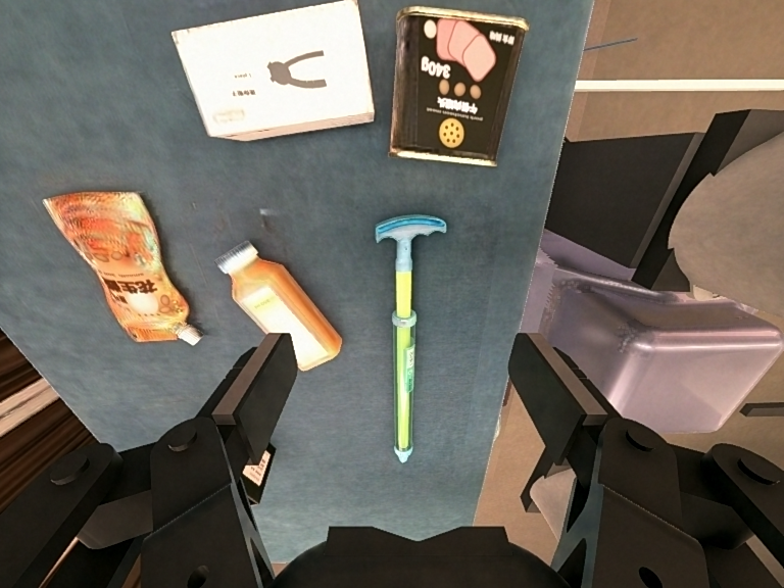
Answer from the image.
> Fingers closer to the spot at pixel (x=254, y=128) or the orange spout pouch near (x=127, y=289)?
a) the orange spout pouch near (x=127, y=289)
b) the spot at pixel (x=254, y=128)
b
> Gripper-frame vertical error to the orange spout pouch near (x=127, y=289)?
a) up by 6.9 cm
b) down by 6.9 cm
b
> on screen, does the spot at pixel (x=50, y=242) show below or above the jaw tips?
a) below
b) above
b
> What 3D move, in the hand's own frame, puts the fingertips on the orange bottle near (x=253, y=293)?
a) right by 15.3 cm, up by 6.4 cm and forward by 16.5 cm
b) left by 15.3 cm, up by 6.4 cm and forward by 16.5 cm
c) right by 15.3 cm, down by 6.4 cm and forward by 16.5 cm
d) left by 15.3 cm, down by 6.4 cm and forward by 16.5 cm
d
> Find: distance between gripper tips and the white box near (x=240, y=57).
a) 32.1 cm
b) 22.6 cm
b
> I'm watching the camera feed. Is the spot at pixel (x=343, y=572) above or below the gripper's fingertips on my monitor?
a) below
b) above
a
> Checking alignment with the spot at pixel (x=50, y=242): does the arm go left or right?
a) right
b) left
b
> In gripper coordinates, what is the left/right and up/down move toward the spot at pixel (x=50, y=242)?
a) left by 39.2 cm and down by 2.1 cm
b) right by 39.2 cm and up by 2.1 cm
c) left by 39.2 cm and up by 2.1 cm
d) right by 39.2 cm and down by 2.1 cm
a
